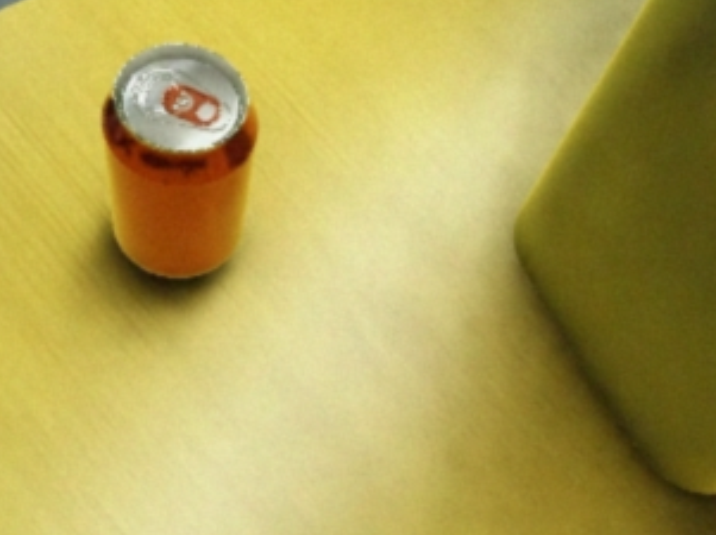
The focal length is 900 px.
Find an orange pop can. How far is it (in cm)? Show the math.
Position in the image: (189, 229)
Edge pixels: (107, 168), (254, 152)
Size in pixels = sqrt((254 - 107)**2 + (168 - 152)**2) = 148 px
Actual size ~ 6.3 cm
Depth = focal length * actual size / size in pixels = 900 * 6.3 / 148 = 38.3 cm
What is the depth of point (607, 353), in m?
0.452
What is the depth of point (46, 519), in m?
0.387
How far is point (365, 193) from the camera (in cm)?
49.7
